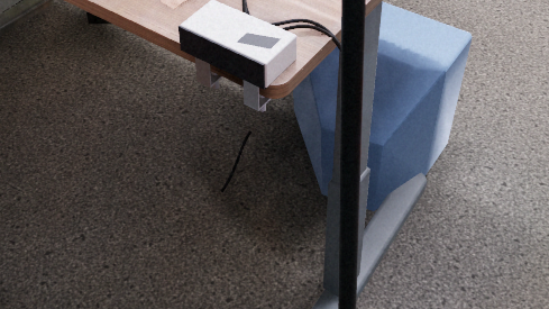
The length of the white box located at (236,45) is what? 14.9 cm
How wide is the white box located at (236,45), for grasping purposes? 8.2 cm
